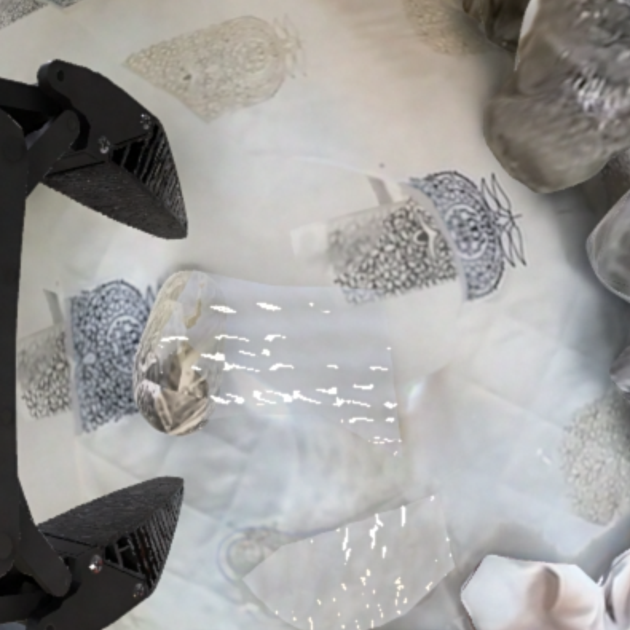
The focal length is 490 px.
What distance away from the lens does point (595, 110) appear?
0.200m

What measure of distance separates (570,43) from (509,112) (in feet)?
0.195

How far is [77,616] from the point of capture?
94 millimetres

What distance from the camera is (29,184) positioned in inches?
3.59

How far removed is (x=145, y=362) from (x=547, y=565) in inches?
9.20

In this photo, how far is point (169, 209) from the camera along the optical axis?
16.0 centimetres

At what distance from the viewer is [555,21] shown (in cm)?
20.0

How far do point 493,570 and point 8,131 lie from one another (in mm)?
290

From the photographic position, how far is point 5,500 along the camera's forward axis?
0.217ft

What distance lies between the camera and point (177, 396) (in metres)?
0.226

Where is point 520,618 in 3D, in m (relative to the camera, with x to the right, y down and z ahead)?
(0.109, 0.161, 0.207)

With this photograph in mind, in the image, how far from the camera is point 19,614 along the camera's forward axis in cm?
8.0

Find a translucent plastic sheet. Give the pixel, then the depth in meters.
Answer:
(351, 594), 0.244 meters

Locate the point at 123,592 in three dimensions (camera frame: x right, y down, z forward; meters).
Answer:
(-0.056, 0.077, 0.115)
